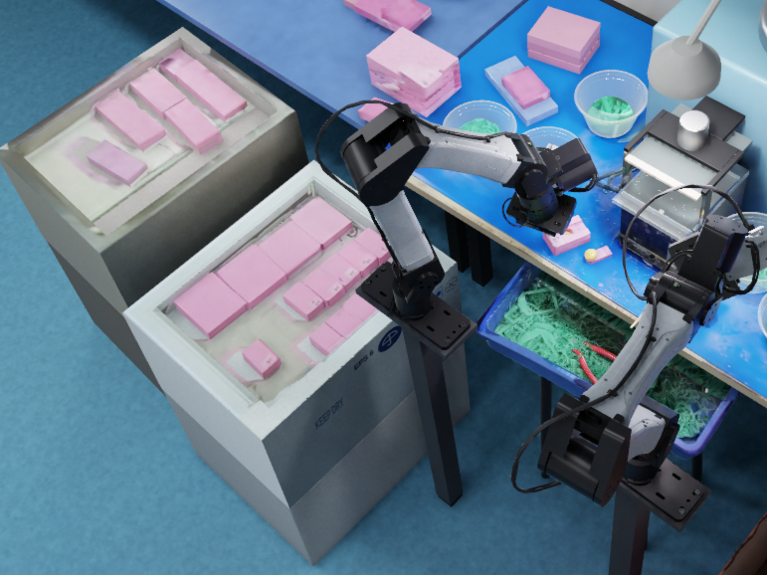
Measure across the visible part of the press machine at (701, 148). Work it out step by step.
Physical span ≈ 17.2 cm
Edge pixels: (632, 138), (744, 155)
Span in pixels = sqrt((744 - 632)^2 + (155 - 138)^2) = 113 px
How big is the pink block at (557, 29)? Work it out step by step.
Physical span ≈ 12.0 cm
Edge pixels: (535, 22), (592, 41)
Span in pixels = sqrt((592 - 535)^2 + (41 - 22)^2) = 60 px
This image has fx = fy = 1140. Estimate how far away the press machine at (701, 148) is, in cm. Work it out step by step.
Distance = focal length * physical span / span in pixels = 1140 * 17.2 / 113 = 173.5 cm
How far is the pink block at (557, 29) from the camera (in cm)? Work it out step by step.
Distance = focal length * physical span / span in pixels = 1140 * 12.0 / 60 = 228.0 cm
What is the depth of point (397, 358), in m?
2.226
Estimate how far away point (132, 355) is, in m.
2.751
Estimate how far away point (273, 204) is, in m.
2.321
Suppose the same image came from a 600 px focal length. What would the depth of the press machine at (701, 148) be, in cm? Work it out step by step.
Distance = focal length * physical span / span in pixels = 600 * 17.2 / 113 = 91.3 cm
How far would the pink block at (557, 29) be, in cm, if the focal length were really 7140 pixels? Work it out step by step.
Distance = focal length * physical span / span in pixels = 7140 * 12.0 / 60 = 1428.0 cm
